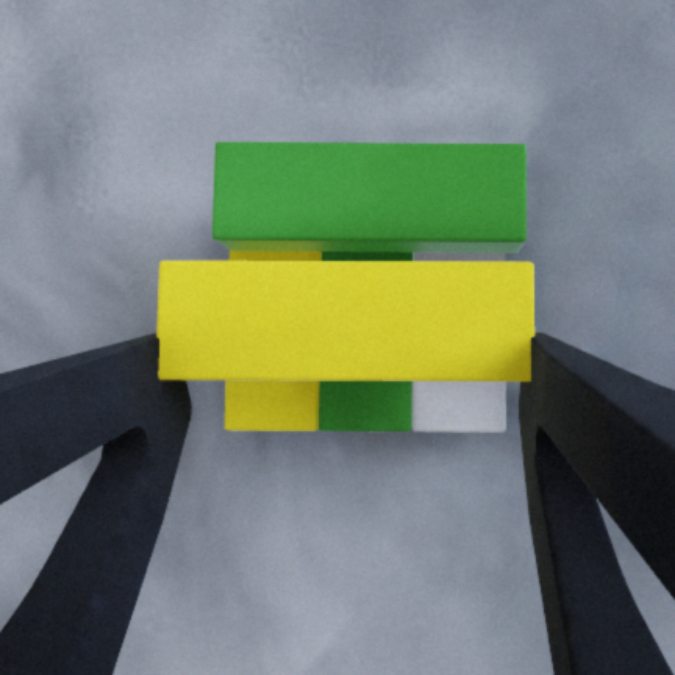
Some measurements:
how far is the hand from the green block seen at (453, 192) at the finger tips
(Unit: cm) Number only. 3.4
